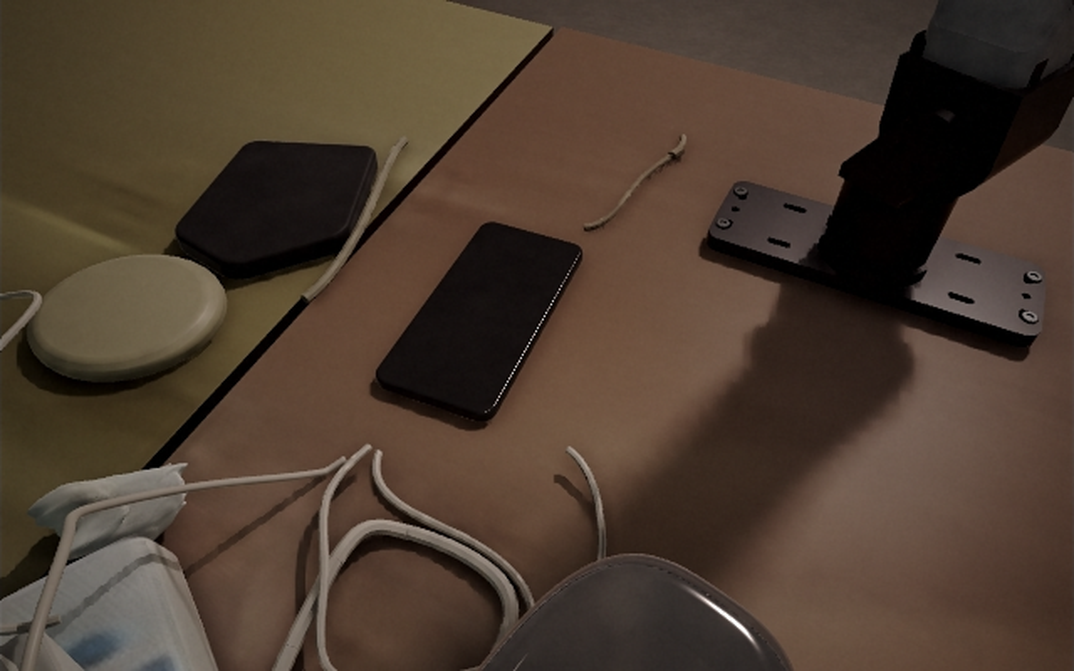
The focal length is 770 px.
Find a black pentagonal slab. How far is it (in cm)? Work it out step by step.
Location: (254, 192)
Edge pixels: (187, 210), (362, 210)
Size in pixels = 362 - 187 = 175 px
True size ≈ 11.3 cm
Depth = focal length × true size / size in pixels = 770 × 11.3 / 175 = 49.7 cm
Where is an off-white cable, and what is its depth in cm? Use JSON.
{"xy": [27, 660], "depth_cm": 18.9}
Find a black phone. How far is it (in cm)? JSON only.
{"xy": [484, 321], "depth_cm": 44.7}
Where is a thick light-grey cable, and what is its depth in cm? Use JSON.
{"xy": [348, 539], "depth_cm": 34.4}
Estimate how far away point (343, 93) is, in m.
0.640
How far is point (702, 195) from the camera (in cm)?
54.6
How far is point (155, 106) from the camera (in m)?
0.622
